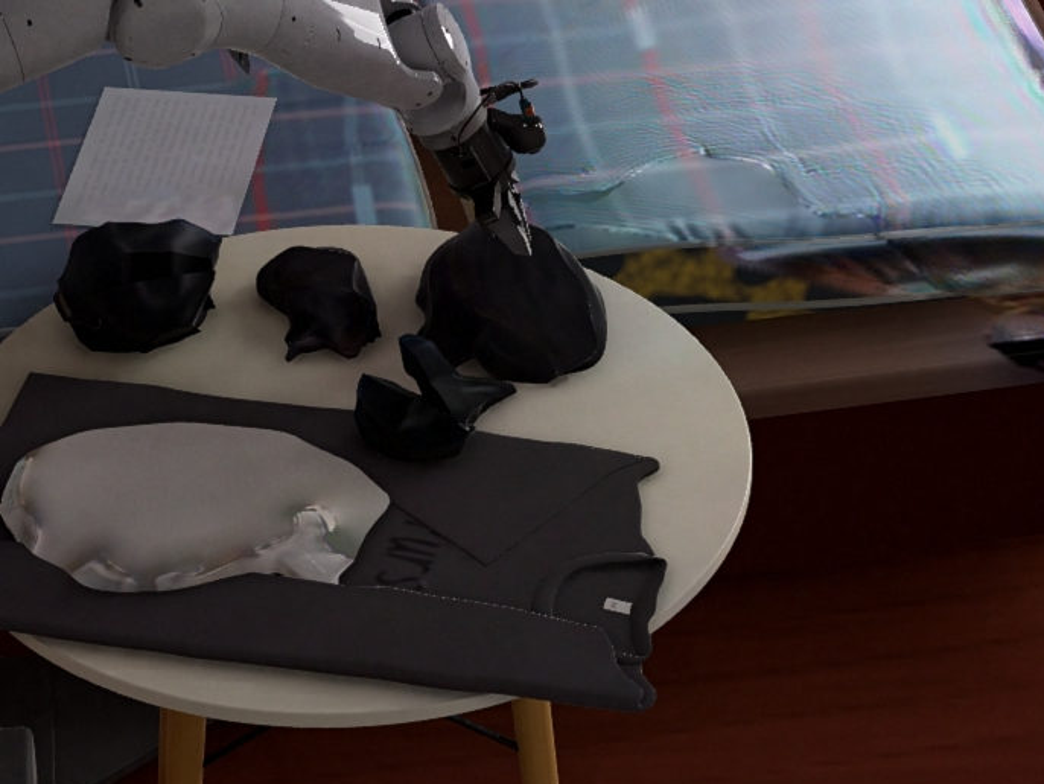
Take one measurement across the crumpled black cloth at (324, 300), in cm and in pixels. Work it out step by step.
Physical span ≈ 9.8 cm
Endpoints: (287, 316), (369, 282)
Span in the image = √((369 - 287)² + (316 - 282)²) = 89 px
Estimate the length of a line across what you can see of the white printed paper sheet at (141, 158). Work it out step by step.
Physical span ≈ 20.9 cm
Endpoints: (79, 155), (253, 166)
Span in the image = √((253 - 79)² + (166 - 155)²) = 174 px
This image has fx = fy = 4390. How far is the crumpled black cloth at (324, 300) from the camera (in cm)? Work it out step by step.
Distance from the camera = focal length · physical span / span in the image = 4390 · 9.8 / 89 = 483.4 cm
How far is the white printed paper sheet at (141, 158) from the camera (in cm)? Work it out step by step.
Distance from the camera = focal length · physical span / span in the image = 4390 · 20.9 / 174 = 527.3 cm
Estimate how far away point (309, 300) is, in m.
4.538
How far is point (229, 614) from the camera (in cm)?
415.4
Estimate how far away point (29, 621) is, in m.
4.145
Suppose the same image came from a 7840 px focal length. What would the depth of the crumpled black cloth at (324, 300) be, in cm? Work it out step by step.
Distance from the camera = focal length · physical span / span in the image = 7840 · 9.8 / 89 = 863.3 cm
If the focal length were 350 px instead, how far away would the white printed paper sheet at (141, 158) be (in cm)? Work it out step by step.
Distance from the camera = focal length · physical span / span in the image = 350 · 20.9 / 174 = 42.0 cm
